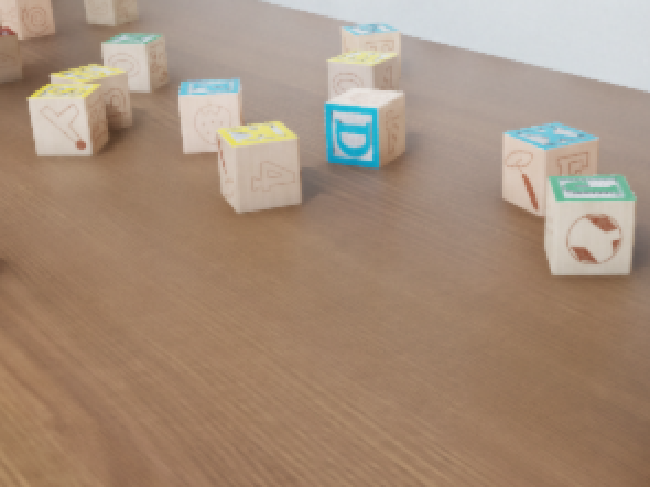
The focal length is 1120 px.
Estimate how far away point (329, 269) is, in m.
0.422
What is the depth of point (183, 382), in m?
0.345
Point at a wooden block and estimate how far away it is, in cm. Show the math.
Location: (78, 128)
Edges: (31, 120), (105, 120)
Apparent size = 105 - 31 = 74 px
Physical size ~ 3.7 cm
Depth = focal length * physical size / apparent size = 1120 * 3.7 / 74 = 56.0 cm
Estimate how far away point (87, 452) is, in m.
0.310
